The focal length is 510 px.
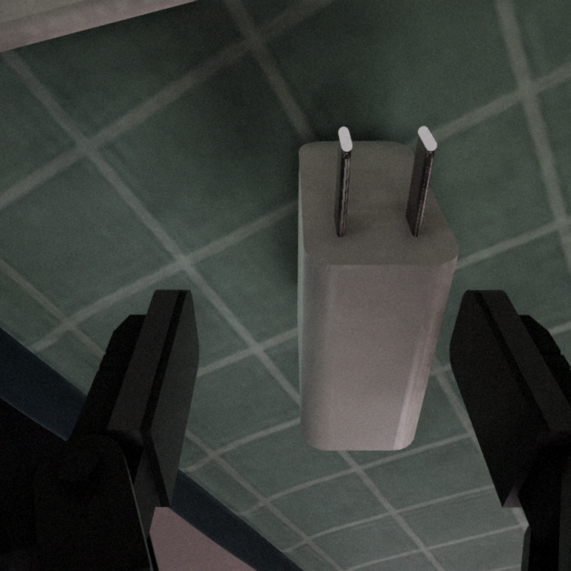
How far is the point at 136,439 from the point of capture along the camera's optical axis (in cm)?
7.8

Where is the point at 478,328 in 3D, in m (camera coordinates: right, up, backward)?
(0.038, -0.008, -0.100)

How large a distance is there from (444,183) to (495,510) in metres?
0.166

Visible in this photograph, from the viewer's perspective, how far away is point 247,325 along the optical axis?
15.7cm

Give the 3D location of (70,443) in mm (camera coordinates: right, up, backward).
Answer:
(-31, -23, -73)

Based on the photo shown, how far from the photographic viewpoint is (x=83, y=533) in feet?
0.207

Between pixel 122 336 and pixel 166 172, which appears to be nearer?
pixel 122 336

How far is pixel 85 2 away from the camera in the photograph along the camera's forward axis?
76mm

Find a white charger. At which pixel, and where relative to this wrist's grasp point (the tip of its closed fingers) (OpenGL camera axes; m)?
(387, 335), offset (0.009, 0.000, 0.022)

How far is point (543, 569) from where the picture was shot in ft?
0.257

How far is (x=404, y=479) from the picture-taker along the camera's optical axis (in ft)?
0.686

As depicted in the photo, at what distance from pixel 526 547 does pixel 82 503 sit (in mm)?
69

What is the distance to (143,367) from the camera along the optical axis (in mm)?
87

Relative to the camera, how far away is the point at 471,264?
0.143 metres

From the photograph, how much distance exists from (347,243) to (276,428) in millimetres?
121

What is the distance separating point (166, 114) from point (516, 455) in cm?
10.0

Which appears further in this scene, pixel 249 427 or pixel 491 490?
pixel 491 490

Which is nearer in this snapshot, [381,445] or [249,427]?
[381,445]
